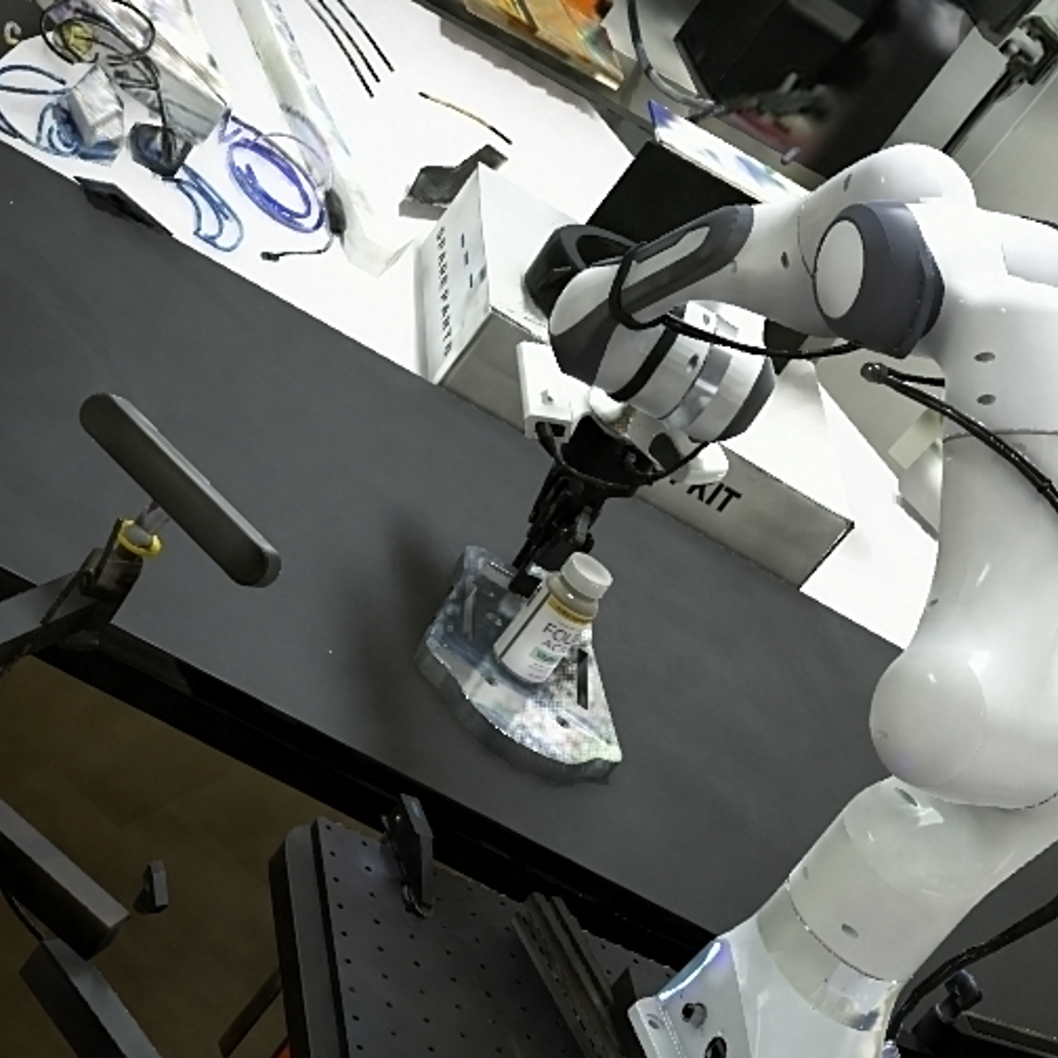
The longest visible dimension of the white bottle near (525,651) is 0.09 meters.
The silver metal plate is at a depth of 3.00 meters.
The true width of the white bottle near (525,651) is 0.05 meters.
